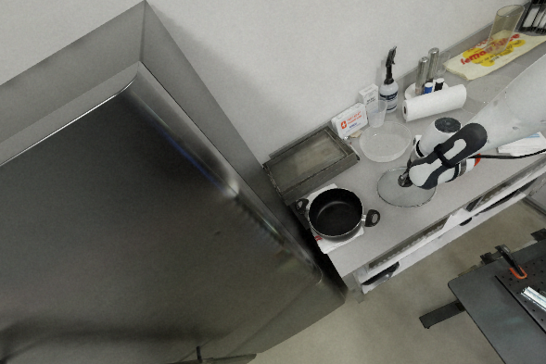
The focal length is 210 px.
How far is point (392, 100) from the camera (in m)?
1.212
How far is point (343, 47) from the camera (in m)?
1.012
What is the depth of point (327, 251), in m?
0.956
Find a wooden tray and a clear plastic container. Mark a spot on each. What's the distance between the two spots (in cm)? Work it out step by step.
Wooden tray: at (302, 158), depth ≈ 122.9 cm
Clear plastic container: at (393, 135), depth ≈ 118.3 cm
Difference in the image plane ≈ 52.0 cm
Depth difference = 122.9 − 118.3 = 4.6 cm
Total distance = √(difference in the image plane² + depth difference²) = √(52.0² + 4.6²) = 52.2 cm
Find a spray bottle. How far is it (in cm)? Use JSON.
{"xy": [390, 96], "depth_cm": 119.1}
